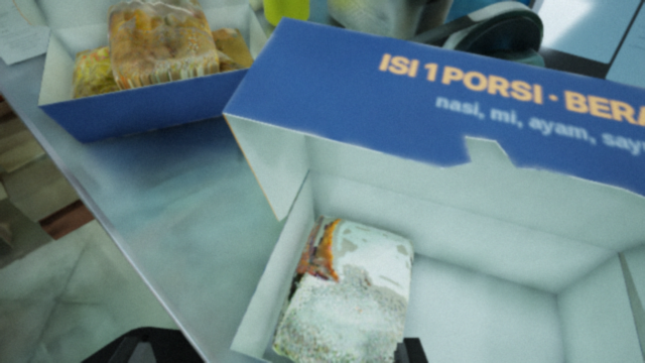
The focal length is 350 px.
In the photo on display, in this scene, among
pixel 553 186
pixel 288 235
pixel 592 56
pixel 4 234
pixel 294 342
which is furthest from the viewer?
pixel 4 234

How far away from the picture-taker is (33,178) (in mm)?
1071

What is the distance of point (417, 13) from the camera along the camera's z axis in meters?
0.323

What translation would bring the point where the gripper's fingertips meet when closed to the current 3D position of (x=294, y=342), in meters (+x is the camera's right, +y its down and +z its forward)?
(0.001, 0.029, 0.057)

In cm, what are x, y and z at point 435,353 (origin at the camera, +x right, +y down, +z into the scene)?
(6.2, 9.5, 19.2)

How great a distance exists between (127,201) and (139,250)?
44 millimetres

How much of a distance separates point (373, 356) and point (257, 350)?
0.194 feet

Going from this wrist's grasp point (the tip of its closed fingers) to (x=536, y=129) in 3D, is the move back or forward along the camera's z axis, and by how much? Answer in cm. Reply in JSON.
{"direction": "back", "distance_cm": 3.0}

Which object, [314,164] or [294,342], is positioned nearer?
[294,342]

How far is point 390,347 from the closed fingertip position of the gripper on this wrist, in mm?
80

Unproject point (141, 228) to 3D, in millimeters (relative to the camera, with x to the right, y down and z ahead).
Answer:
(-122, 32, 236)

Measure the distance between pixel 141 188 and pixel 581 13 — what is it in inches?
16.34

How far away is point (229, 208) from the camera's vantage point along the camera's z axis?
0.249 m

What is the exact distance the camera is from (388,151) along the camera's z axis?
0.081 m

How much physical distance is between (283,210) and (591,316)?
172mm

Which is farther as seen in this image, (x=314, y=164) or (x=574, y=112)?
(x=314, y=164)

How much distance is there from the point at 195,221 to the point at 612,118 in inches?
8.90

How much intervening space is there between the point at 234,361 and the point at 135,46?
0.222 metres

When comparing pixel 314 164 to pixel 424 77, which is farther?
pixel 314 164

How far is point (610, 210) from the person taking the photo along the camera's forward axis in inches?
5.96

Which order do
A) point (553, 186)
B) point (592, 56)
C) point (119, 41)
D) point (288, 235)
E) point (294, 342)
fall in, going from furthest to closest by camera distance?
point (592, 56)
point (119, 41)
point (288, 235)
point (294, 342)
point (553, 186)

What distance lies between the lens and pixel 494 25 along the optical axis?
24.2 cm

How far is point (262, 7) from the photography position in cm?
43.2

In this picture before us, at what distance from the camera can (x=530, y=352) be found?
0.195 meters

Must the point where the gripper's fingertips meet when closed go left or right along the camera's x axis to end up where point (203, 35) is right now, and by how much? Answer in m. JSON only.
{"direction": "left", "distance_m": 0.078}

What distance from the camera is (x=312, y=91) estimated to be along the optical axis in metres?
0.092

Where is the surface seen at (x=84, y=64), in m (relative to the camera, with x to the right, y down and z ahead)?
(-0.199, -0.098, 0.292)
